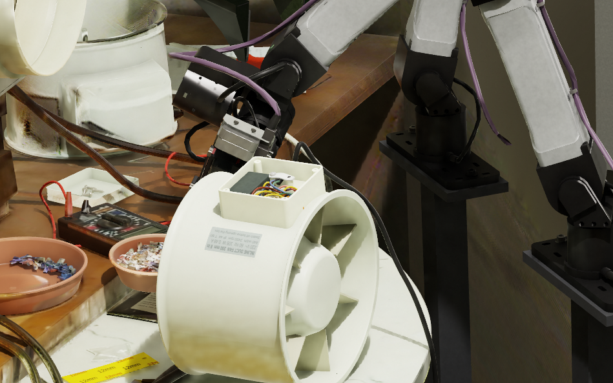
The white cylindrical housing near (296, 285) and the small clear plastic bag near (120, 349) sit about 27 centimetres from each other.
Weighing the white cylindrical housing near (296, 285) against the spot at pixel (438, 155) for camera distance, the nearer is the white cylindrical housing near (296, 285).
The distance between the lens and the small clear plastic bag near (120, 349) is 325 centimetres.
The distance from the camera to the spot at pixel (114, 77) is 367 centimetres.
A string stretched from the spot at pixel (447, 238) to the spot at pixel (145, 155) would measure 38 centimetres.
The Euclidean distance from the spot at pixel (114, 77) to the spot at pixel (331, 58) measures 45 centimetres.
Measured point to point, the spot at pixel (534, 252) and the spot at pixel (227, 19) are 47 centimetres apart.
